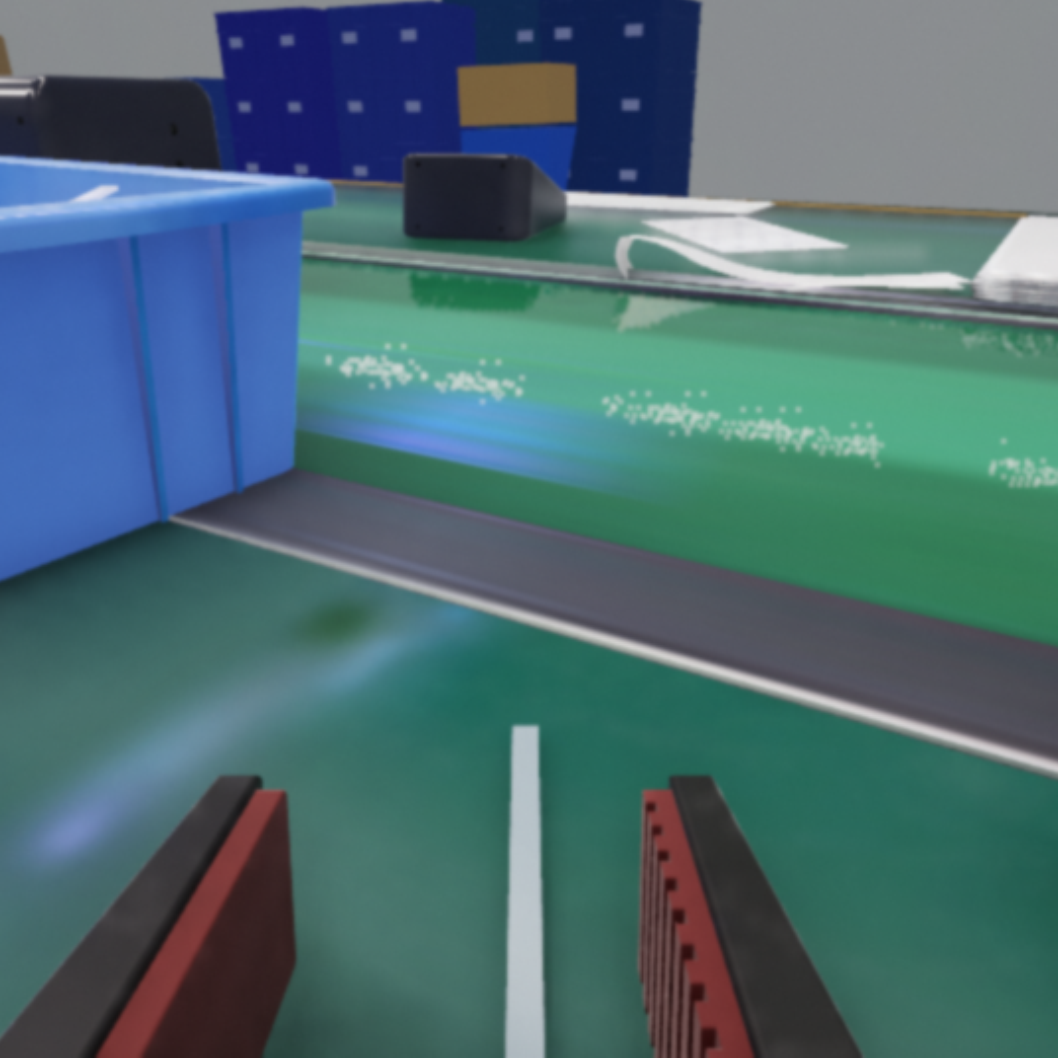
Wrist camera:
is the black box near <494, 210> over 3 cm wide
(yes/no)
Yes
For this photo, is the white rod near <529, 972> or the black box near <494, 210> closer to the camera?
The white rod
